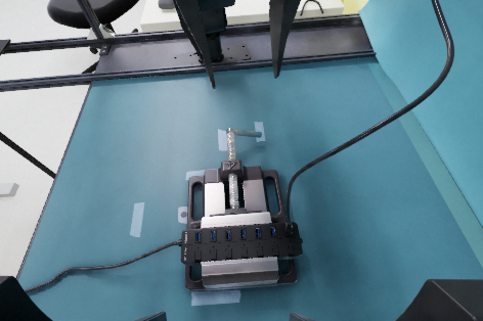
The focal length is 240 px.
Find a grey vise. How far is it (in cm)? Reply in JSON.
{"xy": [228, 174], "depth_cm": 39.7}
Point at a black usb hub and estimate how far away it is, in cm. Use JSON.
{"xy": [273, 245], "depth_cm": 32.4}
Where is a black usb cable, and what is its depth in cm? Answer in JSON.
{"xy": [344, 146], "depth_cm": 16.3}
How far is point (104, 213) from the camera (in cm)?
42.5
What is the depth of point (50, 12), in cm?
141.0
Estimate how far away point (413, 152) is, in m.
0.449
